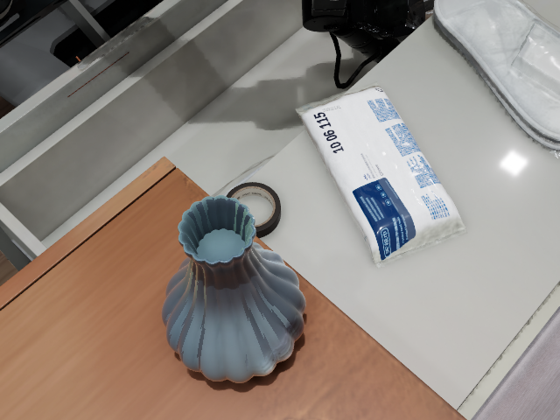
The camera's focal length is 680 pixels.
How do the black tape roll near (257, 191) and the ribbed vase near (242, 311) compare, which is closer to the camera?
The ribbed vase is the nearer one.

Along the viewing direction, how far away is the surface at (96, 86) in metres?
I'd estimate 0.881m.

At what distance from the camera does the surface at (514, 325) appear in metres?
I'd say 0.669m.

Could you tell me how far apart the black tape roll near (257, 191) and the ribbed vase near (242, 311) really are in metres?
It comes to 0.321m.

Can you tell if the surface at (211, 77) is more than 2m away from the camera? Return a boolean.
False

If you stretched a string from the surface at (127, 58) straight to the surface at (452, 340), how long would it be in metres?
Looks like 0.545m.

